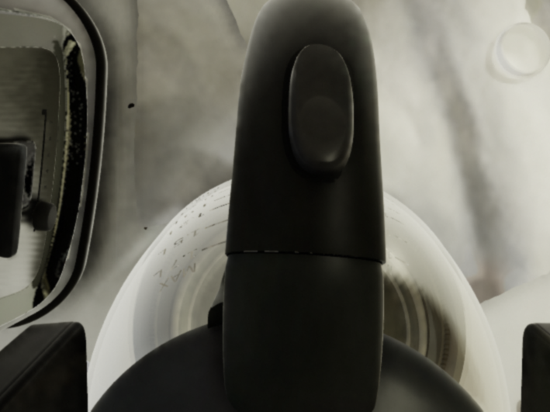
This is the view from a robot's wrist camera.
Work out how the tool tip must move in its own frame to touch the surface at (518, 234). Right: 11.2 centimeters, then down: 1.6 centimeters, then forward: 21.0 centimeters.
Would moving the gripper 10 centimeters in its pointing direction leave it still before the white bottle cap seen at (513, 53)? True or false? True.
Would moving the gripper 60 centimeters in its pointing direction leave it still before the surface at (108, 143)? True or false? False.
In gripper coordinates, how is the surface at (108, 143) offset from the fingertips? Left: 9.5 centimeters, then up: 2.7 centimeters, then forward: 24.5 centimeters.
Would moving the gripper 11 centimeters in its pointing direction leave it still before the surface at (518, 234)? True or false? True.
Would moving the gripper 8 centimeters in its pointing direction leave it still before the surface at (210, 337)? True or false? False.
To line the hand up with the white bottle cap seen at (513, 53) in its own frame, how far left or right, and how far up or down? Right: 10.6 centimeters, then up: 7.0 centimeters.
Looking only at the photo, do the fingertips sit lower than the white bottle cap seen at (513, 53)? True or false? True.
